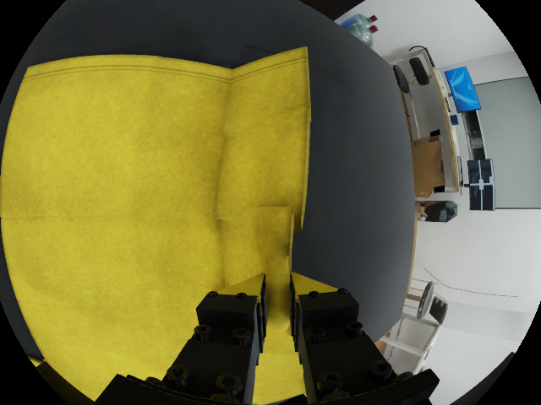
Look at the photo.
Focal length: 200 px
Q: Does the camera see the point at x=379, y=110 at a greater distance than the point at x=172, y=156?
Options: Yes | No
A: Yes
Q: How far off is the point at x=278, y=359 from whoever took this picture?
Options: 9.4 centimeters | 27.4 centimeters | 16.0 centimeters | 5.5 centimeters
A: 16.0 centimeters
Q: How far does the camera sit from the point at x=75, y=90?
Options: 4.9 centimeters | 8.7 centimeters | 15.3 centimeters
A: 8.7 centimeters
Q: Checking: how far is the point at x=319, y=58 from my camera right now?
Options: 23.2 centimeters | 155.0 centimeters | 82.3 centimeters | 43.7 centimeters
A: 23.2 centimeters
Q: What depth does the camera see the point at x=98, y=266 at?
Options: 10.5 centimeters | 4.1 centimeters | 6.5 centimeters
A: 10.5 centimeters
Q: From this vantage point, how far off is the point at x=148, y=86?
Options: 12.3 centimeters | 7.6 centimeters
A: 12.3 centimeters
